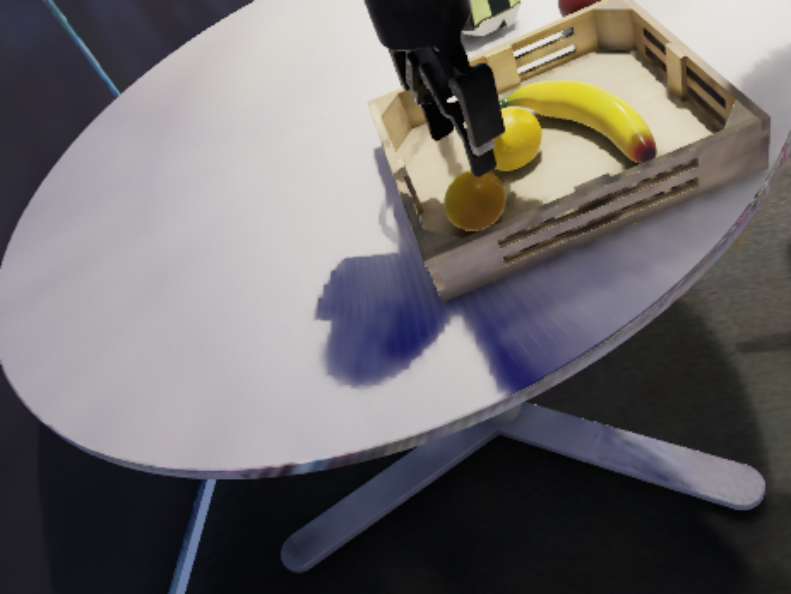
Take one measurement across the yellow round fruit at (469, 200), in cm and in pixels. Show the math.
True span ≈ 5.4 cm
Opposite edges: (445, 198), (504, 203)
Apparent span = √((504 − 445)² + (203 − 198)²) = 59 px
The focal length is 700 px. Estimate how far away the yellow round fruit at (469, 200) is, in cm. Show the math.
Depth = focal length × true span / apparent span = 700 × 5.4 / 59 = 64.1 cm
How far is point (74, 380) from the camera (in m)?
0.70
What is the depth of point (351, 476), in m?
1.43
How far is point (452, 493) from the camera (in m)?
1.34
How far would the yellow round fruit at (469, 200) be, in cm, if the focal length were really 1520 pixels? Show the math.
Depth = focal length × true span / apparent span = 1520 × 5.4 / 59 = 139.1 cm
